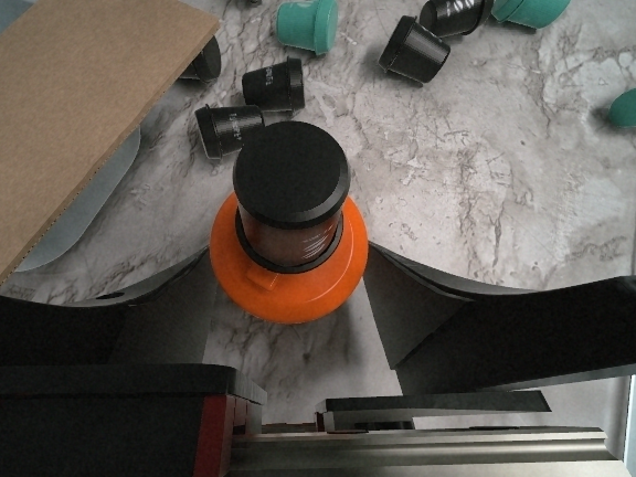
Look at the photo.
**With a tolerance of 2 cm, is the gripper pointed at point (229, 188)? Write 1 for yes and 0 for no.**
0

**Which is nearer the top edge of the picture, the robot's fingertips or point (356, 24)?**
point (356, 24)

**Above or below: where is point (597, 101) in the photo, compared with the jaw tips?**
above

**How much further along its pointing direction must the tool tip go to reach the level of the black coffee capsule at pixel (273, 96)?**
9.8 cm

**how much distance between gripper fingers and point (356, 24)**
21.1 cm

